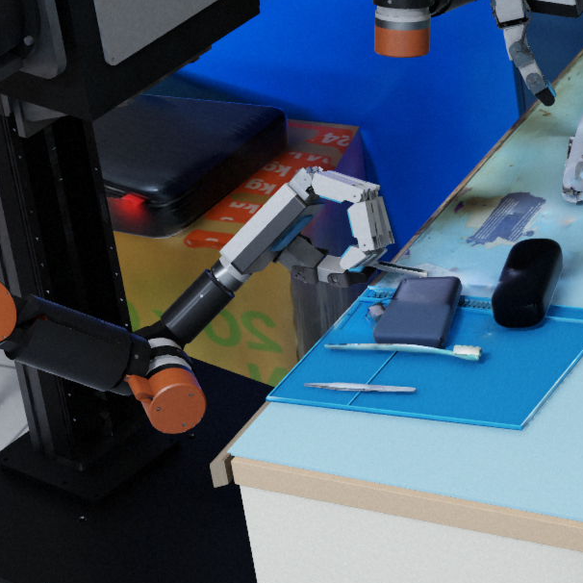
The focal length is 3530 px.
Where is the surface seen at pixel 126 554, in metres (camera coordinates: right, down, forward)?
(-0.213, 0.340, 4.585)

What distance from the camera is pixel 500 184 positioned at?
167.88 inches

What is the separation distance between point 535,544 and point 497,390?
0.778ft

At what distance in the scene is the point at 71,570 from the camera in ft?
14.999

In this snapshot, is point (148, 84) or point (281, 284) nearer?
point (148, 84)

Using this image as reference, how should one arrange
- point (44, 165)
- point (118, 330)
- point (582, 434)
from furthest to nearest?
point (44, 165), point (118, 330), point (582, 434)

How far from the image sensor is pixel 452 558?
377.0cm

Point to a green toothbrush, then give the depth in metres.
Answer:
[458, 350], 3.922 metres

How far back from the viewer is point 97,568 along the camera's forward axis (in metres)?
4.569

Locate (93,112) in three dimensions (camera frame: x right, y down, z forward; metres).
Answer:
(-0.232, -0.211, 4.151)

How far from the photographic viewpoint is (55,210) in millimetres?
4577

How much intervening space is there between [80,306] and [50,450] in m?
0.252

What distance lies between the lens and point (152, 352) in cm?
406.8

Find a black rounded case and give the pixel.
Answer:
(509, 304)

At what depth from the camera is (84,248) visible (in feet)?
15.218

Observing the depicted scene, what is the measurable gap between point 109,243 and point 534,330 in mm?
832

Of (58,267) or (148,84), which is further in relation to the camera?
(58,267)

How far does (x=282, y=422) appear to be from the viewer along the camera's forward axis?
3888 mm

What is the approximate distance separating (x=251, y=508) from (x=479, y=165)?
0.647 meters
